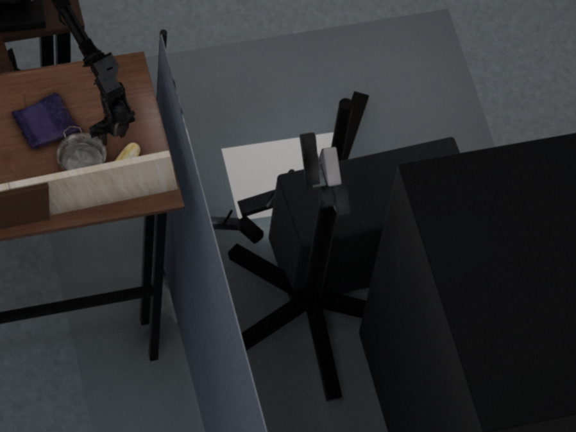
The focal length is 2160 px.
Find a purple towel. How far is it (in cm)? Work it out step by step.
Location: (56, 118)
Edges: (22, 132), (67, 110)
Size in pixels = √((67 - 22)² + (132 - 110)²) = 50 px
Physical size ≈ 10.7 cm
Distance = focal length × physical size / size in pixels = 2160 × 10.7 / 50 = 462.2 cm
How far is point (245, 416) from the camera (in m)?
4.365
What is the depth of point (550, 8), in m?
5.710
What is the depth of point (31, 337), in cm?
509.5
